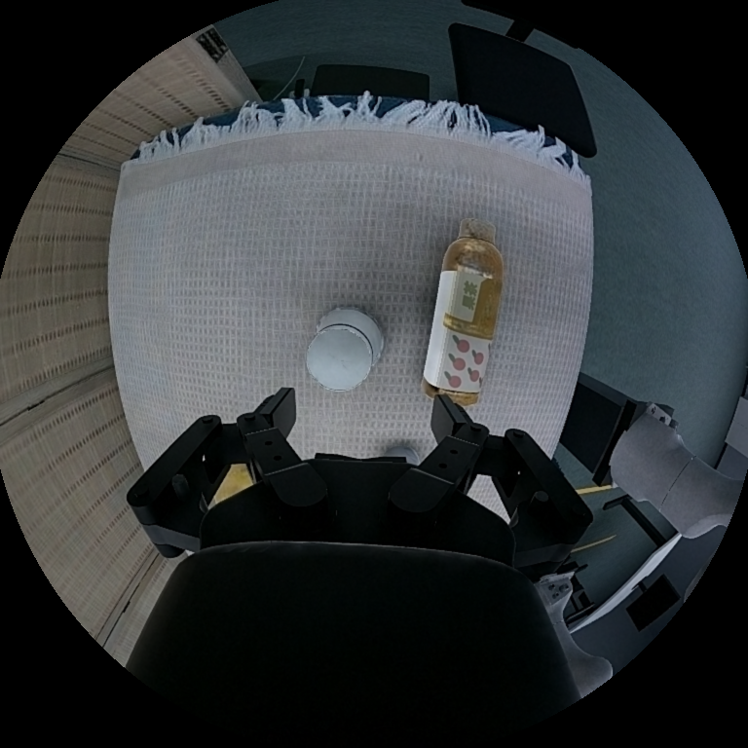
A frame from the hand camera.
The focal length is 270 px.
**Shift needed to aim at the amber drink bottle at pixel (465, 290), excluding any forward motion, in centimeters? Answer in JSON. Use signs: + is right and up.**
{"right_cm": 8.5, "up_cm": 6.7}

**Shift needed to aim at the white cup at pixel (352, 351), excluding any forward motion, in centimeters? Answer in JSON. Count right and up as positive.**
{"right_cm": -1.0, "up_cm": 1.9}

**Shift needed to aim at point (392, 185), excluding any forward motion, in centimeters? Answer in JSON. Use signs: + is right and up.**
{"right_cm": 2.7, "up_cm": 18.2}

**Shift needed to aim at point (317, 365), excluding any forward motion, in centimeters? Answer in JSON. Positive means right and up.**
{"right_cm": -3.8, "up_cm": 0.7}

**Shift needed to aim at point (409, 345), excluding any forward motion, in centimeters? Answer in JSON. Positive means right and up.**
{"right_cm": 4.6, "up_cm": 0.7}

**Along the approach vector, what's the offset from the TCP to the white cup at pixel (352, 351), in centimeters? Answer in JSON.**
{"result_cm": 5.7}

**How much approach distance remains between the fingertips and the amber drink bottle at pixel (465, 290), in centimeters? Answer in JSON.**
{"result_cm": 8.2}

**Would point (317, 365) remain out ahead of the end effector after it moves 10 centimeters forward? Answer in JSON.**
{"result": false}

